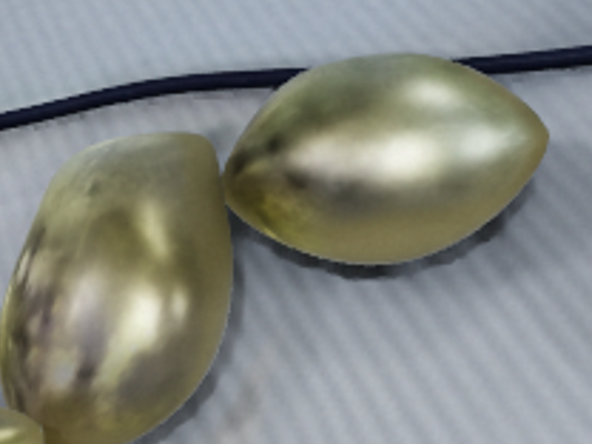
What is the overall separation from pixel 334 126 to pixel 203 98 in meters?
0.084

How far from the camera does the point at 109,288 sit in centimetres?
24.4

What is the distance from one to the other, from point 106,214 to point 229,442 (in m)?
0.059

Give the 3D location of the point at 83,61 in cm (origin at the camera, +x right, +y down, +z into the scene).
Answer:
(-6.9, -5.2, 35.4)

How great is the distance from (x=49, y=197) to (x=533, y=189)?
0.122 m

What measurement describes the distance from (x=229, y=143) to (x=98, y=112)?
0.154 feet

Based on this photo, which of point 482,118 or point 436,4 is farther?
point 436,4

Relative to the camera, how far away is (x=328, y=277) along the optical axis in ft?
0.931

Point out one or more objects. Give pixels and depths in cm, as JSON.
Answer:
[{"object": "dark navy power cord", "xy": [21, 115], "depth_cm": 33.4}]

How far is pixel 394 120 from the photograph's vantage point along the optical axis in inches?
10.05

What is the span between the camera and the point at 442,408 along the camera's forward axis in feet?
0.843

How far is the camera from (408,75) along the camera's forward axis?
26.2 centimetres

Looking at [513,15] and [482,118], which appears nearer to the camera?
[482,118]

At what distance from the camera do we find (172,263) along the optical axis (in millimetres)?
246

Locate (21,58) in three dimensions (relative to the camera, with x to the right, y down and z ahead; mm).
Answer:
(-92, -55, 361)

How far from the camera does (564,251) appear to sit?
27.8 cm

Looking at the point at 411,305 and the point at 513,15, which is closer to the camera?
the point at 411,305

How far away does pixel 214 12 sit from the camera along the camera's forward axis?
0.358 meters
